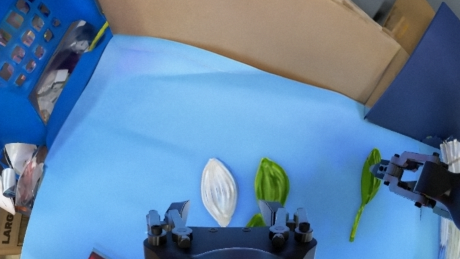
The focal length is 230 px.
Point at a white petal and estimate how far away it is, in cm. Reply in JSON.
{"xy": [229, 204], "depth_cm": 25.2}
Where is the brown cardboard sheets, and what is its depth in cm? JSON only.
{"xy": [208, 24], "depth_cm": 28.8}
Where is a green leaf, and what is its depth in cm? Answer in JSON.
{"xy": [265, 179], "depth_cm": 26.3}
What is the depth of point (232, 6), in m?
0.260
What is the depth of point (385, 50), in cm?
24.1
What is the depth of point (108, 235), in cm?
24.4
